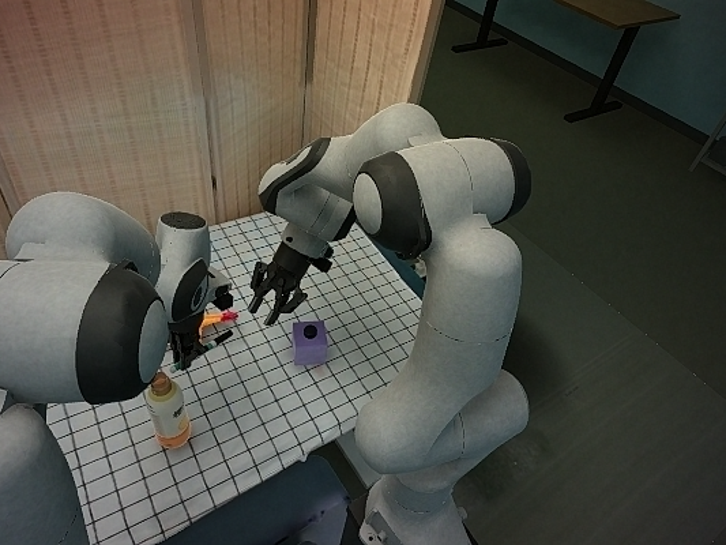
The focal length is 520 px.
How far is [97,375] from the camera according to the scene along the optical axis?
1.235ft

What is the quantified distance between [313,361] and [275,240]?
1.430 ft

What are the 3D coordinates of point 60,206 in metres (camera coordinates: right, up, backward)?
(-0.261, 0.057, -0.452)

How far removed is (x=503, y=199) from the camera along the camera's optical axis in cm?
58.8

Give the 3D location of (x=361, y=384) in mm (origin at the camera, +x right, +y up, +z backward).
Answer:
(-2, -253, -1171)

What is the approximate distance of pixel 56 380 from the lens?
37.5 centimetres

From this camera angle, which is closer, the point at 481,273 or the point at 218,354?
the point at 481,273

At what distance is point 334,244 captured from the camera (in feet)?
4.91

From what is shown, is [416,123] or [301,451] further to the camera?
[301,451]

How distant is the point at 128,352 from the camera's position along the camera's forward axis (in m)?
0.38

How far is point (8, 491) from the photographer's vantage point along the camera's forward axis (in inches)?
13.69

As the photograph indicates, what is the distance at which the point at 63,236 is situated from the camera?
1.454 ft

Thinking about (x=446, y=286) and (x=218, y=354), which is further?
(x=218, y=354)

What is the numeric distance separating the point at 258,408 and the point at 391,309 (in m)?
0.43

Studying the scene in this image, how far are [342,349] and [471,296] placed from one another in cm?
72.4

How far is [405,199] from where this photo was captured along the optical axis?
1.750 feet

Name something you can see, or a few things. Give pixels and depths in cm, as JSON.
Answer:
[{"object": "purple cube", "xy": [311, 350], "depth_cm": 115.5}, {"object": "orange juice bottle", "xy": [170, 394], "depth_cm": 90.9}]

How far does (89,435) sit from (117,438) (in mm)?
55
